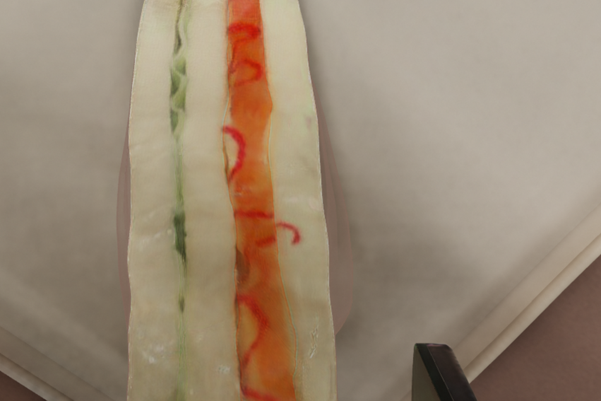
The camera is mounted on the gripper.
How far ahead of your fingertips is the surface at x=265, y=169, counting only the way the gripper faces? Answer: 3.7 cm
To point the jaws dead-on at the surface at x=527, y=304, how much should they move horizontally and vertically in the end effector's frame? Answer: 10.6 cm to the right, 2.6 cm down
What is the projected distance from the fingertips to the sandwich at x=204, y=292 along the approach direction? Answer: 1.6 cm
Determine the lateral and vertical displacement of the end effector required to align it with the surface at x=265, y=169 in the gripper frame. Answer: 1.5 cm to the right, 3.4 cm up
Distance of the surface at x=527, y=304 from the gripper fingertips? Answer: 14.3 cm
